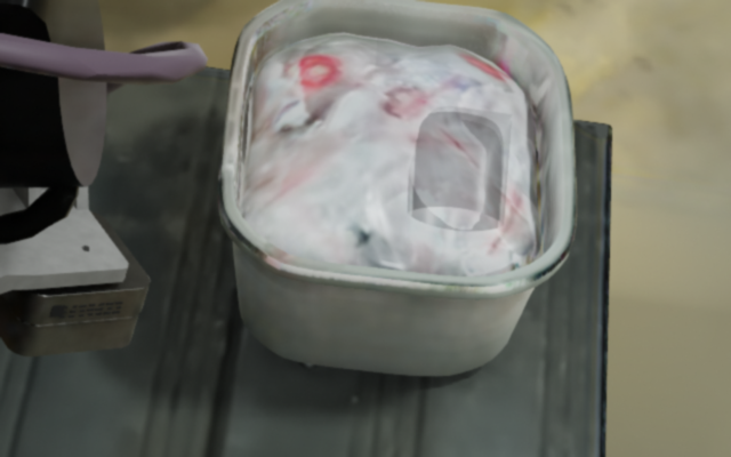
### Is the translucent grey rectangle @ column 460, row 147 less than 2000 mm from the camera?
Yes

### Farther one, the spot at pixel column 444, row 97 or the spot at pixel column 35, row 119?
The spot at pixel column 444, row 97

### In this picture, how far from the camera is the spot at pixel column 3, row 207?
About 551 mm

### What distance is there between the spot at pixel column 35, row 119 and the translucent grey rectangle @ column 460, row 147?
About 326 mm

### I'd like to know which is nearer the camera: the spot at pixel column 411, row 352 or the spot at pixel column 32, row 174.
The spot at pixel column 32, row 174

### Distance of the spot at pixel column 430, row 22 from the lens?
About 799 mm

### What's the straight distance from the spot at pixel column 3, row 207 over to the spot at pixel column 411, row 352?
About 251 mm

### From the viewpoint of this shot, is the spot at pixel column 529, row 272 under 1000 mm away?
Yes

